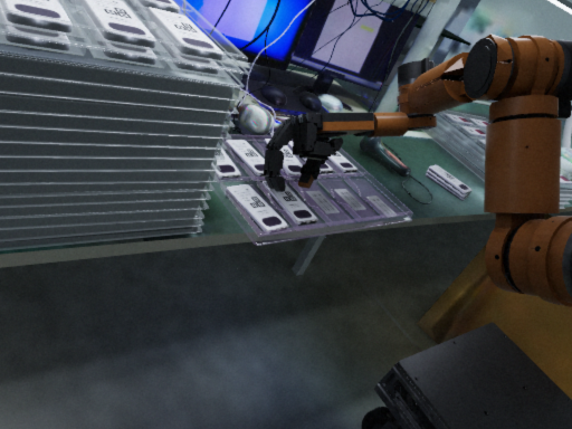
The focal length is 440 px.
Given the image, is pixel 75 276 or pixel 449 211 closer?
pixel 449 211

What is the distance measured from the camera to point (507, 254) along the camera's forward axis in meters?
0.706

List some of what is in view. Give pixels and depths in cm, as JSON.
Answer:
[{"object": "tray", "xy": [25, 245], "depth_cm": 58.8}]

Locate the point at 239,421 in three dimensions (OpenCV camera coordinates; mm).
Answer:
(-141, 628, 1322)

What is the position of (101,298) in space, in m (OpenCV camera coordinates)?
(-0.627, 0.286, 1.462)

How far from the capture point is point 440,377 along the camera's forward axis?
1223mm

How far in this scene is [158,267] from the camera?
5.509 feet

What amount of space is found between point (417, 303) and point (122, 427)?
149.0 centimetres

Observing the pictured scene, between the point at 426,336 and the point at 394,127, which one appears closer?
the point at 394,127

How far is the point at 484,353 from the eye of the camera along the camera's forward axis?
138.6 cm

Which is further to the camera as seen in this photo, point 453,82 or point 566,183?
point 566,183

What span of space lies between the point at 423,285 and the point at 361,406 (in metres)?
0.951

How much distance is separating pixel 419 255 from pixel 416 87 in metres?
1.811

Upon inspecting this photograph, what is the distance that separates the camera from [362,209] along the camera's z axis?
3.491 feet

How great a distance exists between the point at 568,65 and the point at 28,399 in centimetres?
138.9

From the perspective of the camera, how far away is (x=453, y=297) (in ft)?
6.265

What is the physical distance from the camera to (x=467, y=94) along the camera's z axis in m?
0.766

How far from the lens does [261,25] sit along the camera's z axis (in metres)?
1.208
